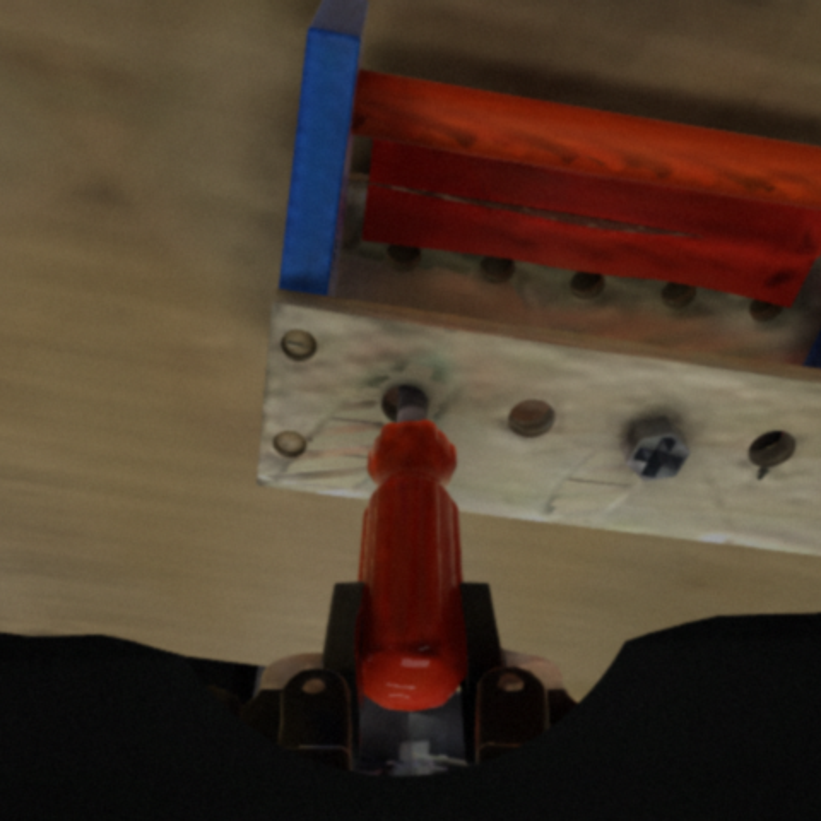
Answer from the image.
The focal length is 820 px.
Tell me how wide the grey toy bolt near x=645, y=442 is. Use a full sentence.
Width-wise, the grey toy bolt near x=645, y=442 comes in at 0.021m.
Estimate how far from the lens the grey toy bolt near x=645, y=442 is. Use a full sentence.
The grey toy bolt near x=645, y=442 appears at a camera distance of 0.253m.
